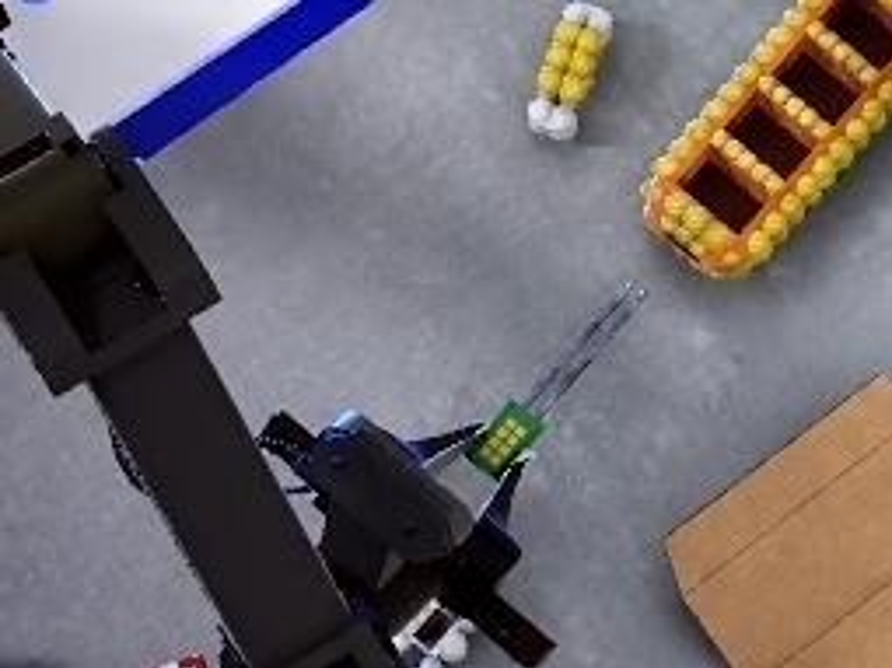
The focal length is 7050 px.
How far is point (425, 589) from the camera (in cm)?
330.3
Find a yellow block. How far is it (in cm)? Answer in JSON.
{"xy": [568, 54], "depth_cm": 342.7}
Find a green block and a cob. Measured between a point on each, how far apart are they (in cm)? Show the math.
Green block: pixel (515, 435), depth ≈ 338.7 cm
Cob: pixel (743, 208), depth ≈ 345.2 cm
Offset in the image plane ≈ 15.6 cm
Depth offset = 345.2 - 338.7 = 6.5 cm
Distance = sqrt(offset in the image plane^2 + depth offset^2) = sqrt(15.6^2 + 6.5^2) = 16.9 cm
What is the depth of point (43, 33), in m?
3.46
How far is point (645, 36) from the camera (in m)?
3.48
